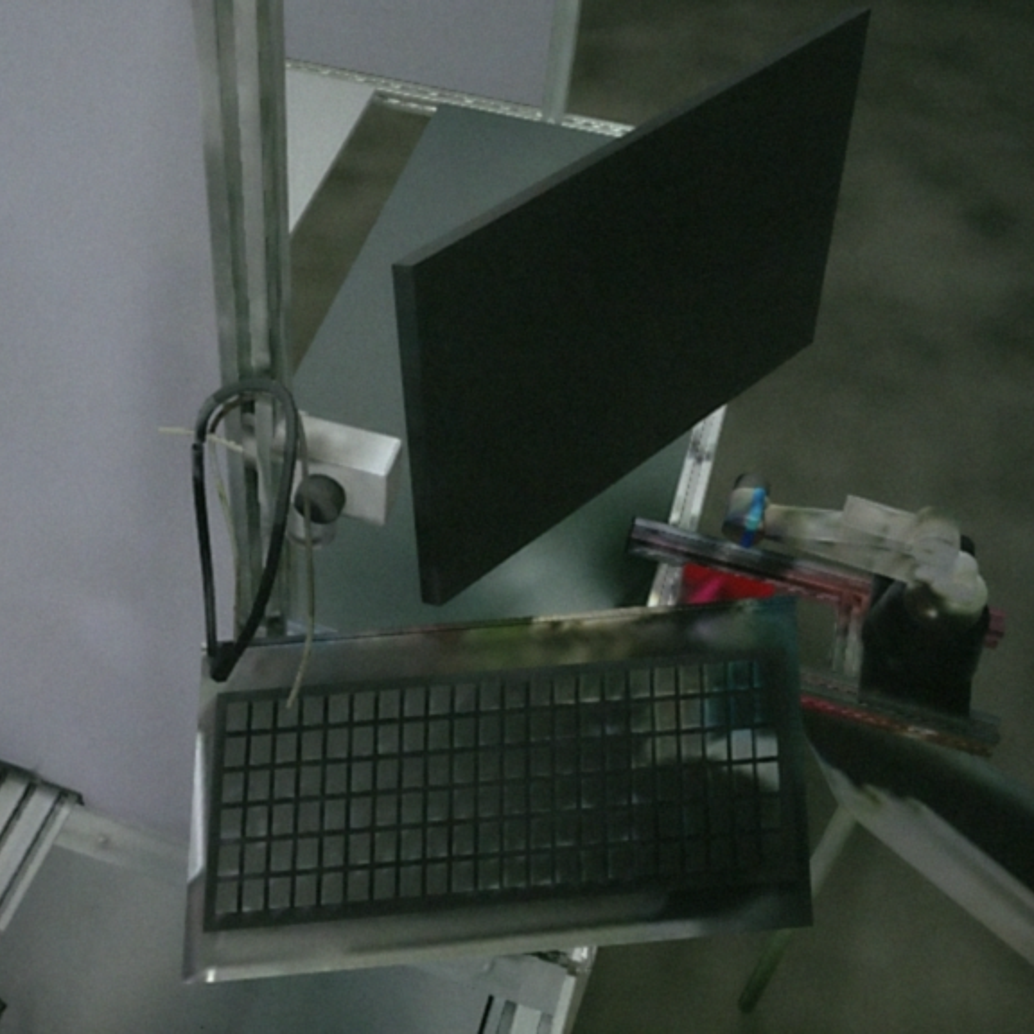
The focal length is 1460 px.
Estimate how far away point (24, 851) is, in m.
1.25
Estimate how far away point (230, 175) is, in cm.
66.6
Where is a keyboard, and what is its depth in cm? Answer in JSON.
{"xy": [282, 823], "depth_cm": 85.6}
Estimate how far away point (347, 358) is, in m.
1.70
